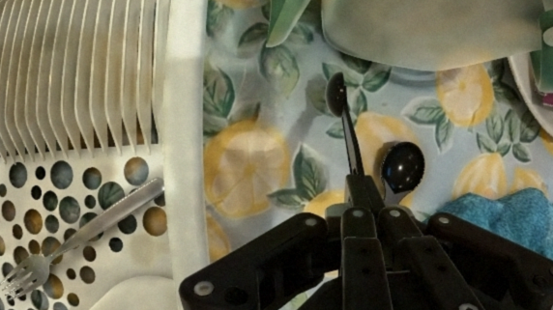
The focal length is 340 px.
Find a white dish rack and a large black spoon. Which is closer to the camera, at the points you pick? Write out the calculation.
White dish rack: pixel (29, 78), depth ≈ 21.5 cm
Large black spoon: pixel (402, 160), depth ≈ 29.4 cm
Comparison: 21.5 < 29.4
Closer: white dish rack
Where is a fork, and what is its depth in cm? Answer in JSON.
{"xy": [158, 186], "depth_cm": 25.7}
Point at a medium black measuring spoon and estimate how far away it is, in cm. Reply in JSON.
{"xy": [336, 97], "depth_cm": 23.1}
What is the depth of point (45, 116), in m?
0.23
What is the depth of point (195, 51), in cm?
16.8
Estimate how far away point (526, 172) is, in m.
0.32
